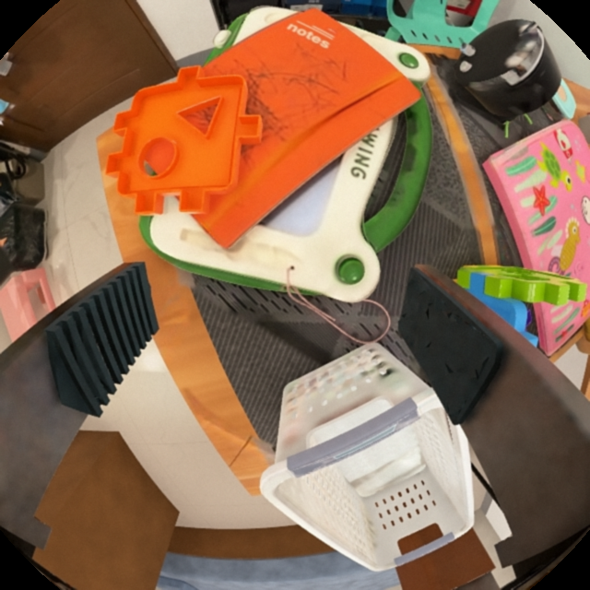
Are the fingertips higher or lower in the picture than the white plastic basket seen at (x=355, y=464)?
higher
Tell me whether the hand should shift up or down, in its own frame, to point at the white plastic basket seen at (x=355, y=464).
down
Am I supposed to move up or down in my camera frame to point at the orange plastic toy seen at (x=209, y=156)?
up
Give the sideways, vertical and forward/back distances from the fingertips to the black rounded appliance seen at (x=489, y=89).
18.9 cm right, then 14.7 cm up, then 13.3 cm forward
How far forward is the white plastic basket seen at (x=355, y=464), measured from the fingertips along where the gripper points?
8.5 cm
